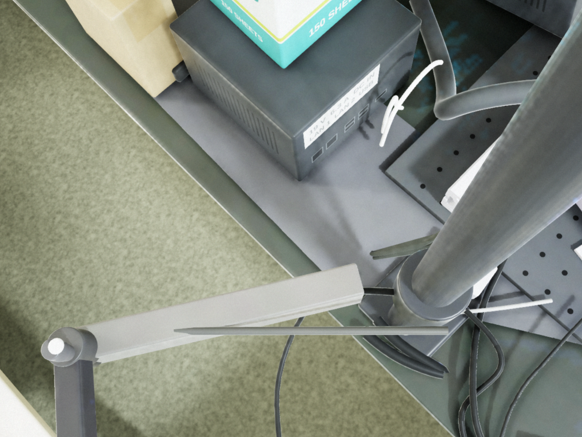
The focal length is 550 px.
Prompt: Can you tell how far the point at [45, 179] is from the camera? Answer in a sentence.
Response: It's 141.2 cm away.

Prompt: Can you tell how far the point at [33, 334] is from the camera? Answer in a sentence.
Response: It's 129.1 cm away.

Prompt: Can you tell how far the point at [81, 385] is from the camera? Answer in a sentence.
Response: It's 33.1 cm away.

Prompt: Can you tell how far the point at [324, 119] is from the camera? Answer in a sentence.
Response: It's 49.3 cm away.

Prompt: Can you tell how far the point at [142, 155] is from the camera? Answer in a sentence.
Response: It's 141.2 cm away.

Prompt: Can you tell how far the point at [242, 0] is from the camera? Answer in a sentence.
Response: It's 45.4 cm away.

Prompt: Give me the depth of the point at [35, 16]. Tell me briefly.
Response: Close to 66.3 cm.

